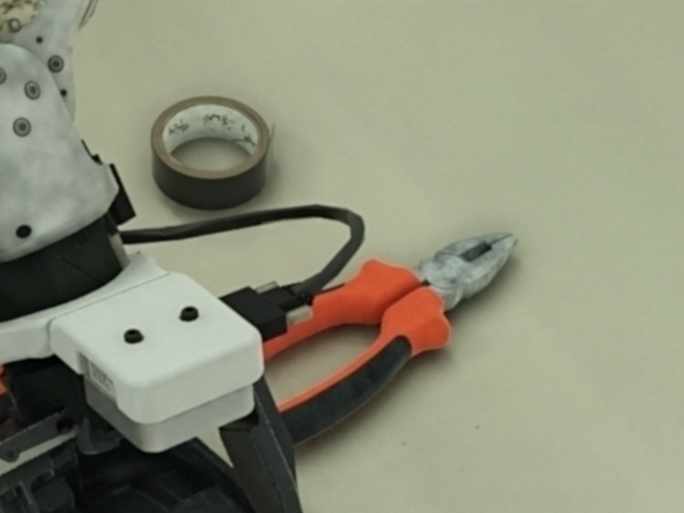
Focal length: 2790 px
* **the black tape roll width:** 4.8 centimeters.
* **camera-to-black tape roll distance:** 109.7 centimeters.
